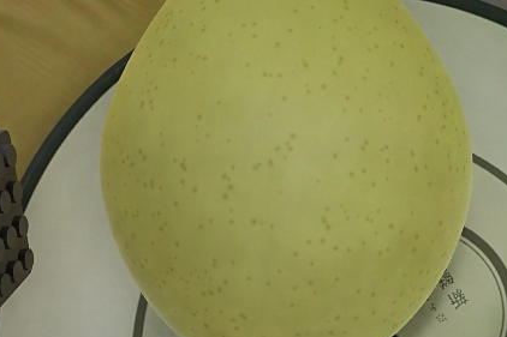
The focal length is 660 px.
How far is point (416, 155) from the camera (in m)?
0.107
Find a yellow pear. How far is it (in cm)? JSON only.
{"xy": [268, 66], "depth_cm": 10.2}
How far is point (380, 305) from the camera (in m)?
0.113
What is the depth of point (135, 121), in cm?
10.8
